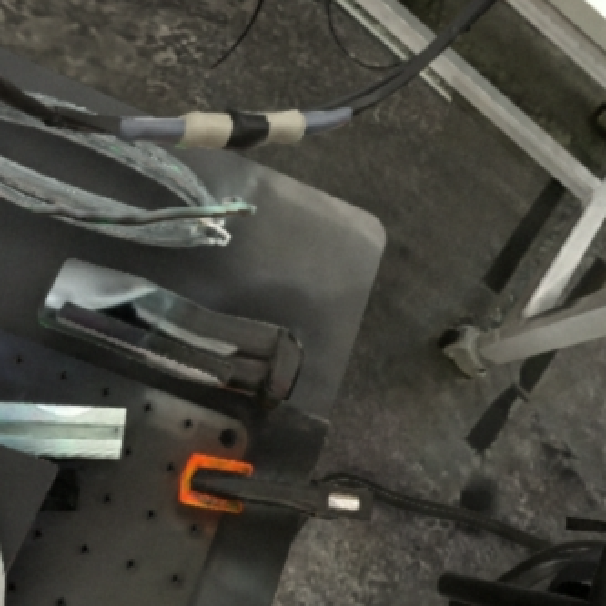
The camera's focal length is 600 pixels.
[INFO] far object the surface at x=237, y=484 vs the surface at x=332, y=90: The surface at x=332, y=90
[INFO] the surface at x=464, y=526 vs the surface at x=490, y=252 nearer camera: The surface at x=464, y=526
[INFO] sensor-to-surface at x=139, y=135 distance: 0.190 m
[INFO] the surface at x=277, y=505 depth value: 0.356 m
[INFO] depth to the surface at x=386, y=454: 1.181 m
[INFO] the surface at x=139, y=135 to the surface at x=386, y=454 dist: 1.070 m
